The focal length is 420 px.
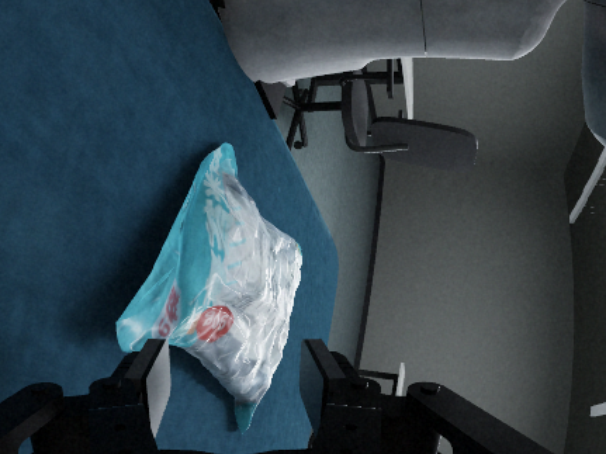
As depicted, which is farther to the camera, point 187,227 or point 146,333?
point 187,227

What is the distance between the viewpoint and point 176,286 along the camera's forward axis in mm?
206

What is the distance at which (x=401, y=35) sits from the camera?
276mm

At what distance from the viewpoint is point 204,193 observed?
24.4cm

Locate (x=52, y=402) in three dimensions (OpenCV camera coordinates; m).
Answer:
(-0.060, 0.041, 0.082)

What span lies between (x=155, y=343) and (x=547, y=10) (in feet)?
0.994

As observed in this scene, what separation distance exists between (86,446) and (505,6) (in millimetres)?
316

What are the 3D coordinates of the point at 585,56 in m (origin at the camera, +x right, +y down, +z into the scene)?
(0.235, -0.144, 0.276)

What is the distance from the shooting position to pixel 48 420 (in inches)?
3.11

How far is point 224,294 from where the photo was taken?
23.0 centimetres

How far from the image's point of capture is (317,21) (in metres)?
0.277

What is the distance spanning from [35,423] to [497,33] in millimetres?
321

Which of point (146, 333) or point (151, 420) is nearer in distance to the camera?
point (151, 420)

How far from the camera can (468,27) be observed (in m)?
0.255

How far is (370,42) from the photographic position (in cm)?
28.8

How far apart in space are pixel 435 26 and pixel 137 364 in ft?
0.899
